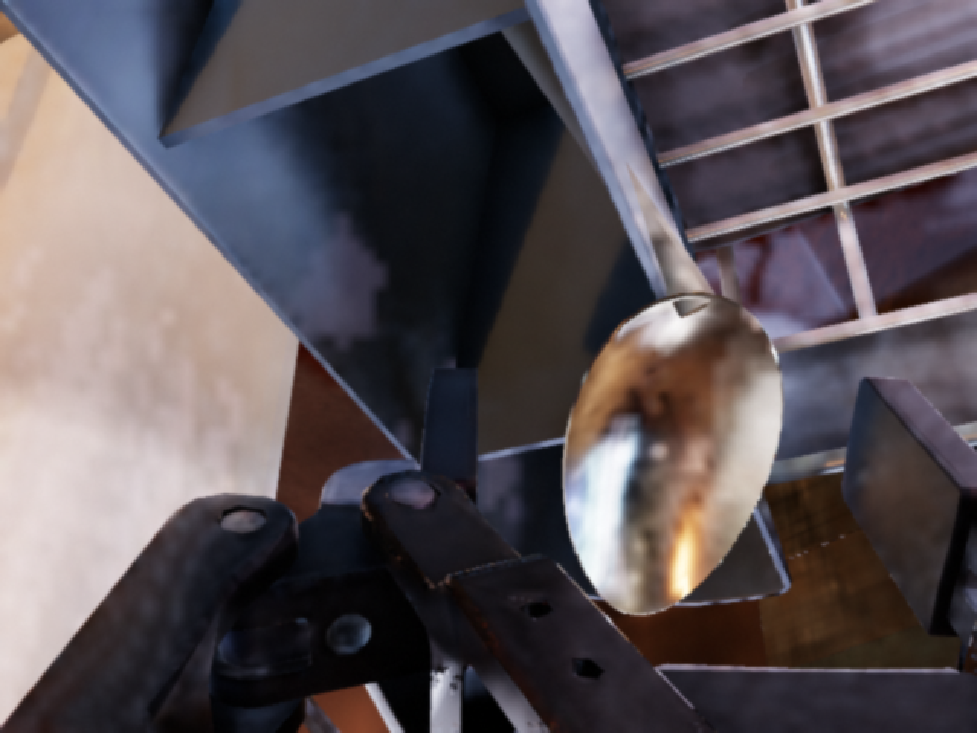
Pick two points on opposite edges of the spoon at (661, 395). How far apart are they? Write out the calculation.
Real size ≈ 3.4 cm
Opposite edges: (583, 378), (781, 422)
Apparent size = √((781 - 583)² + (422 - 378)²) = 203 px
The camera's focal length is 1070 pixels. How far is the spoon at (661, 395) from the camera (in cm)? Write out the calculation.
Distance from the camera = focal length · real size / apparent size = 1070 · 3.4 / 203 = 17.9 cm
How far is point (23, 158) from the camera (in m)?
0.258
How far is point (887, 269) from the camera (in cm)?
39.0
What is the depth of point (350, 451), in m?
0.498
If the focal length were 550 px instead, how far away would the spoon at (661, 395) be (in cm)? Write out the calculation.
Distance from the camera = focal length · real size / apparent size = 550 · 3.4 / 203 = 9.2 cm
